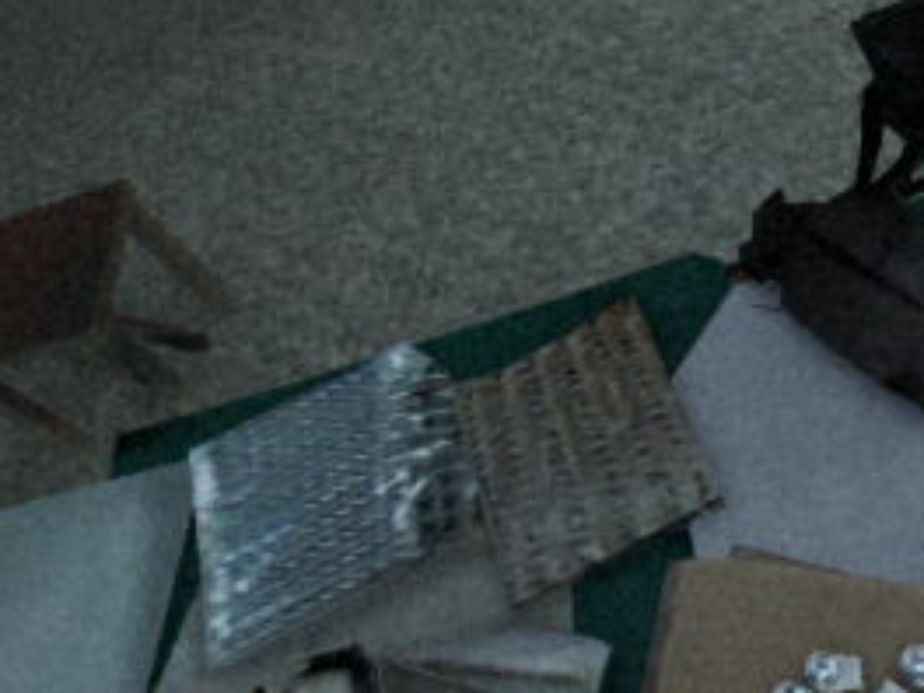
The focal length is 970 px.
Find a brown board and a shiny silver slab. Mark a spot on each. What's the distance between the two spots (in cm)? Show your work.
Brown board: at (575, 432), depth ≈ 76.8 cm
Shiny silver slab: at (397, 491), depth ≈ 78.7 cm
Gap across the image ≈ 15.4 cm
Depth gap = 78.7 - 76.8 = 1.9 cm
Total distance = √(gap across the image² + depth gap²) = √(15.4² + 1.9²) = 15.5 cm
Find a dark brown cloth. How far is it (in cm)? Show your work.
Location: (876, 292)
Opposite edges: (826, 342), (923, 237)
Span in the image = √((923 - 826)² + (342 - 237)²) = 143 px
True span ≈ 10.4 cm
Distance from the camera = focal length × true span / span in the image = 970 × 10.4 / 143 = 70.5 cm
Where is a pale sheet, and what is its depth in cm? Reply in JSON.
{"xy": [57, 677], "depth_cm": 80.5}
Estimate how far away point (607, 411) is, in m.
0.770
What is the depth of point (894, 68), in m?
0.632
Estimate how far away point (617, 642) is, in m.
0.677
